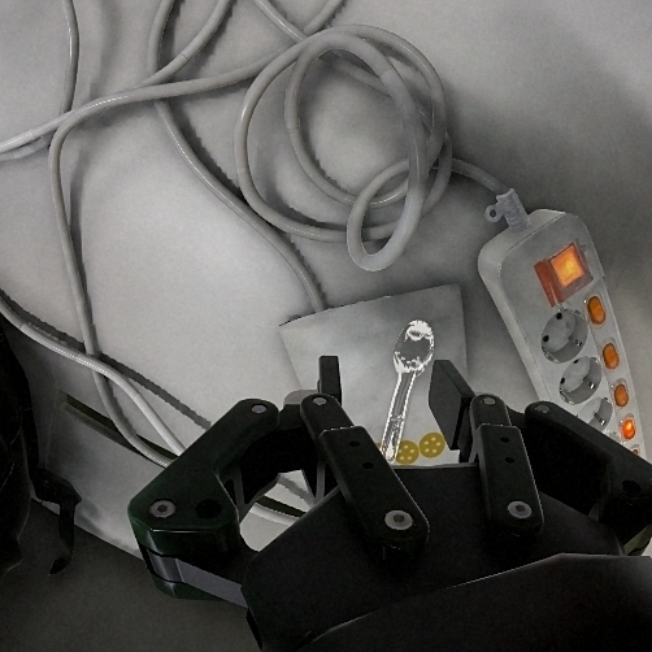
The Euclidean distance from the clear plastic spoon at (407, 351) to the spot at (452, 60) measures 200mm.
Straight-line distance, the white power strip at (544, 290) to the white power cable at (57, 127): 321mm.
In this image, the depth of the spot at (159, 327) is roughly 280mm.
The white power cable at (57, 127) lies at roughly 195mm from the camera.
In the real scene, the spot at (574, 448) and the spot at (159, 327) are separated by 265mm, point to point.
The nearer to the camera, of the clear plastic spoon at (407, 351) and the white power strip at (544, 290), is the white power strip.
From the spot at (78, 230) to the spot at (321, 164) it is 179mm.
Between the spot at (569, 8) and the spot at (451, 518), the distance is 338mm.
